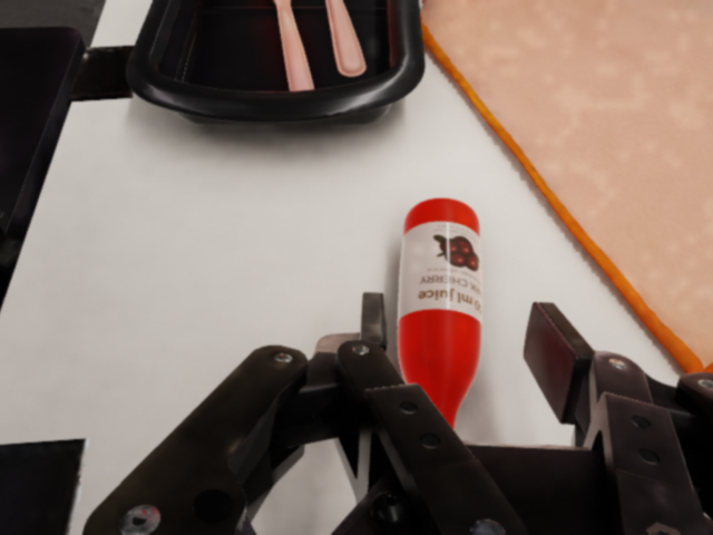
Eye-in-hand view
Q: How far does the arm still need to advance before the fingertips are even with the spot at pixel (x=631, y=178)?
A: 100 mm.
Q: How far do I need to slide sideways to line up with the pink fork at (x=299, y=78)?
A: 71 mm to the left.
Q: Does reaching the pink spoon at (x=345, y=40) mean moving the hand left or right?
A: Left.
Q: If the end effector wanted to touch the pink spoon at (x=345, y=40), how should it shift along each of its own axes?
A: 46 mm to the left, 98 mm up, 173 mm forward.
